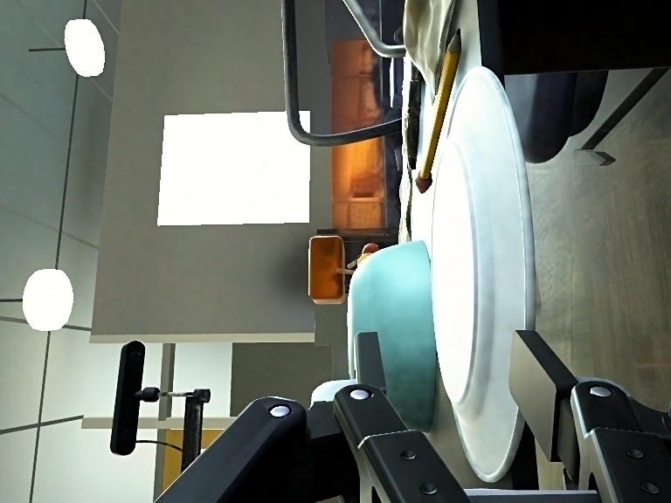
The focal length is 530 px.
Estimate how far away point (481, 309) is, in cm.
19.6
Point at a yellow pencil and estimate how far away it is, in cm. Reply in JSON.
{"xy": [453, 50], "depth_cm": 27.7}
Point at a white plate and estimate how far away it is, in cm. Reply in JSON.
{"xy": [482, 158], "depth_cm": 20.5}
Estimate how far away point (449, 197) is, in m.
0.26
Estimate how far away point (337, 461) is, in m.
0.12
